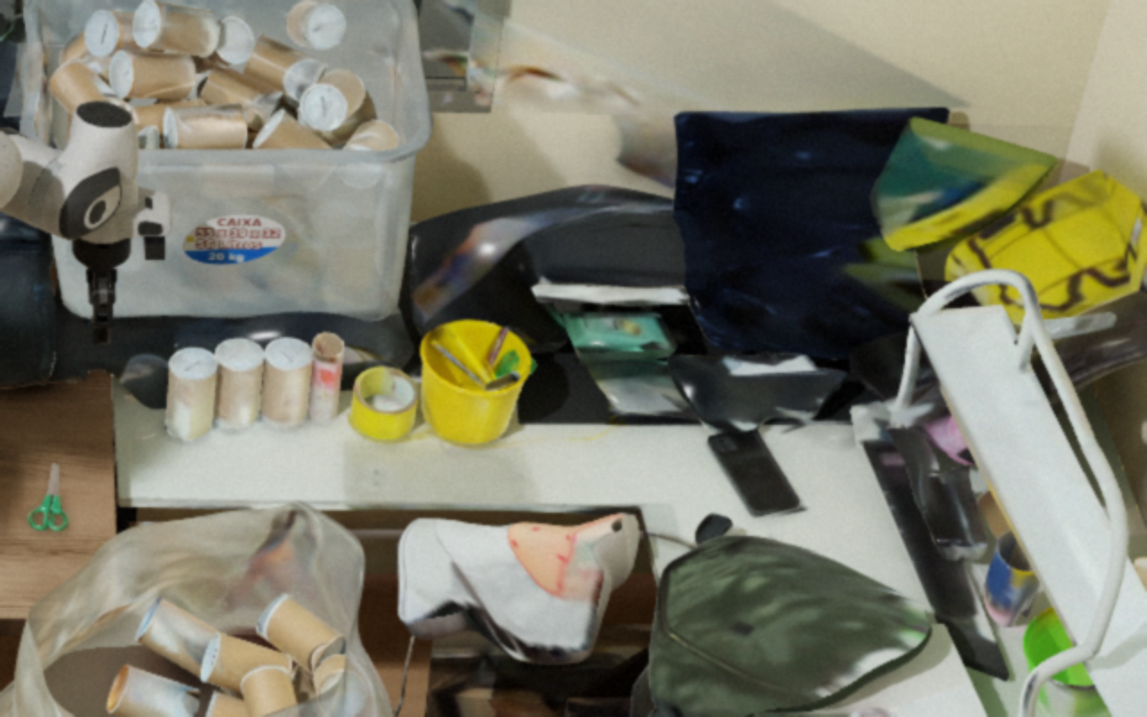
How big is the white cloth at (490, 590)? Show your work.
Real size ≈ 29.0 cm
Endpoints: (399, 593), (616, 588)
Size in the image = √((616 − 399)² + (593 − 588)²) = 217 px
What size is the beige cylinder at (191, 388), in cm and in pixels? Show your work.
Real size ≈ 12.7 cm
Endpoints: (188, 440), (194, 347)
Size in the image = √((194 − 188)² + (440 − 347)²) = 93 px
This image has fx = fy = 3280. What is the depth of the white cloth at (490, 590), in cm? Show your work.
Depth = focal length × real size ÷ size in the image = 3280 × 29.0 ÷ 217 = 438.3 cm
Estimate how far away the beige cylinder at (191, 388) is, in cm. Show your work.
Depth = focal length × real size ÷ size in the image = 3280 × 12.7 ÷ 93 = 447.9 cm
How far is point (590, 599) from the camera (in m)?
4.314
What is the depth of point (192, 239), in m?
4.376
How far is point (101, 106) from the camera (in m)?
4.056
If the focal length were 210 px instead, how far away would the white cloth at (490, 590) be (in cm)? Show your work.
Depth = focal length × real size ÷ size in the image = 210 × 29.0 ÷ 217 = 28.1 cm
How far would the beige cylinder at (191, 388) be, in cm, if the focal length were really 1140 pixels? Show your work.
Depth = focal length × real size ÷ size in the image = 1140 × 12.7 ÷ 93 = 155.7 cm
